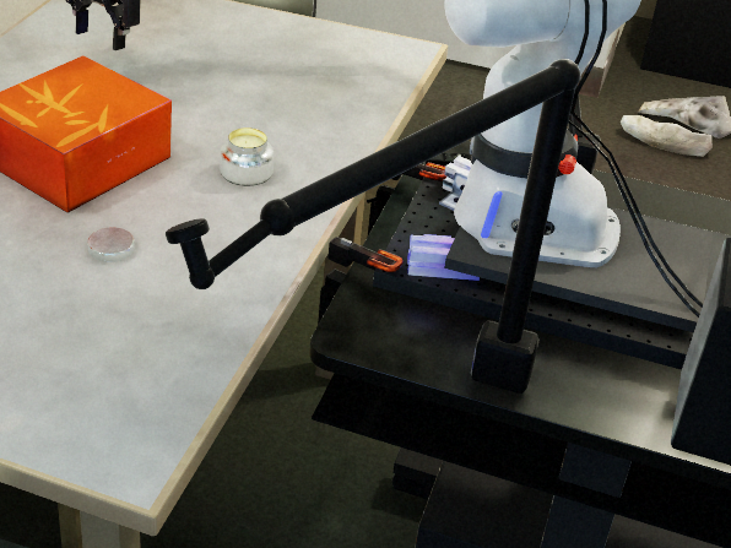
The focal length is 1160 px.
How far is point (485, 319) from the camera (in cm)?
153.2
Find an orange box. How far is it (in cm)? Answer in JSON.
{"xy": [36, 135], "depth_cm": 163.4}
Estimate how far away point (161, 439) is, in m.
1.30
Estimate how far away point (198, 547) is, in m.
2.11
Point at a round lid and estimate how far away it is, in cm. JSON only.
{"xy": [104, 243], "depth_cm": 157.8}
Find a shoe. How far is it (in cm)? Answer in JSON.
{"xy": [656, 137], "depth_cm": 328.7}
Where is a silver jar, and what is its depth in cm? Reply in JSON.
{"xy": [252, 169], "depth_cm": 171.2}
